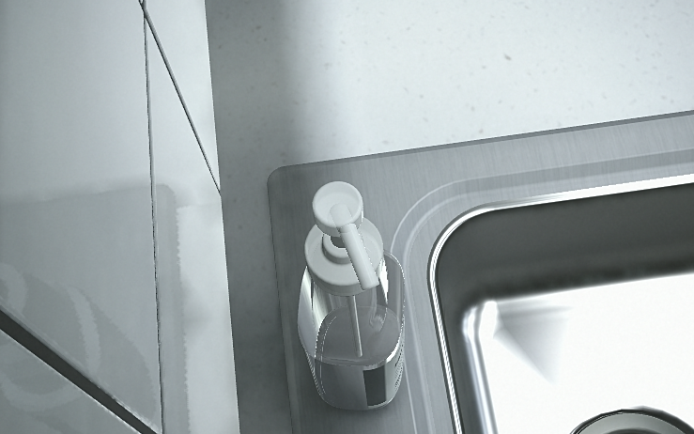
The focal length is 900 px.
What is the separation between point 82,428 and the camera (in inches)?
9.69

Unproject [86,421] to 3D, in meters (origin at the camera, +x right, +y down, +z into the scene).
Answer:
(-0.072, 0.057, 0.251)

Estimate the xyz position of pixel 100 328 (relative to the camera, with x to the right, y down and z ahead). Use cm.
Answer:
(-7.6, 3.4, 27.7)

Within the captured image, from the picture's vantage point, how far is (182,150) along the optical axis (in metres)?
0.48

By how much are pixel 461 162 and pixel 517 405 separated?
192 millimetres

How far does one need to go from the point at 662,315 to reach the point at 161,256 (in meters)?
0.45

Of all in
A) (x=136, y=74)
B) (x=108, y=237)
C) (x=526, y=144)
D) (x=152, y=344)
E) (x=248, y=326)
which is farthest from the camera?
(x=526, y=144)

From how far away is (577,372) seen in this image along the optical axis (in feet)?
2.21

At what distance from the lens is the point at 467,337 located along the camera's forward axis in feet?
2.24

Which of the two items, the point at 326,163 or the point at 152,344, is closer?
the point at 152,344

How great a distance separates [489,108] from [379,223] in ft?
0.38

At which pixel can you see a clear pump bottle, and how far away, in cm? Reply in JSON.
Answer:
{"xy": [350, 272], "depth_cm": 38.4}

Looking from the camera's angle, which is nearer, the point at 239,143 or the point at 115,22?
the point at 115,22

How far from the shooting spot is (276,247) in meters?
0.59

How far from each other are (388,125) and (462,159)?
58 millimetres

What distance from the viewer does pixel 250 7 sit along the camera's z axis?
674 mm

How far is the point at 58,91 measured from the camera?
26.9 centimetres

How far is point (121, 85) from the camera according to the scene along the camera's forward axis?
13.93 inches
